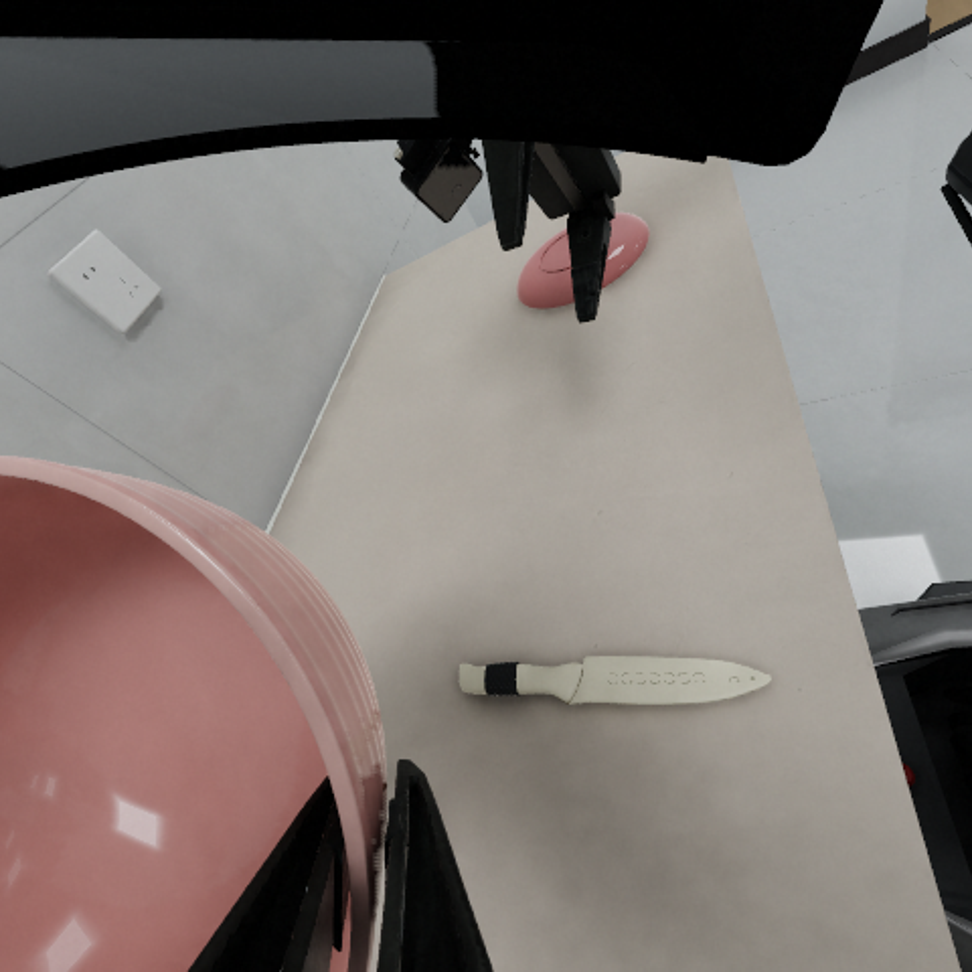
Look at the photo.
Prompt: how far ahead along the gripper direction is the white knife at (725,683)
1: 4.5 in
2: 7.0 in
Response: 2

Prompt: Operator question: is the white knife to the gripper's left in this view?
1: Yes
2: No
Response: 2

